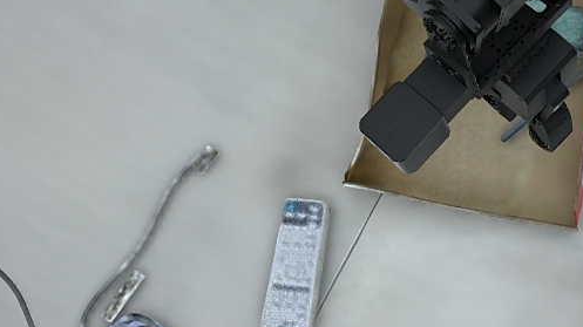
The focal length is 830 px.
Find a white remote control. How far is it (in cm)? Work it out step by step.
Pixel: (309, 226)
Edges: (273, 261), (322, 269)
Size in pixels = sqrt((322 - 273)^2 + (269 - 261)^2) = 50 px
Real size ≈ 5.2 cm
Distance = focal length * real size / size in pixels = 830 * 5.2 / 50 = 86.3 cm
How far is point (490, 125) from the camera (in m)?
0.867
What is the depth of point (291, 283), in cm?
85.0
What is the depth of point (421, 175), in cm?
87.0
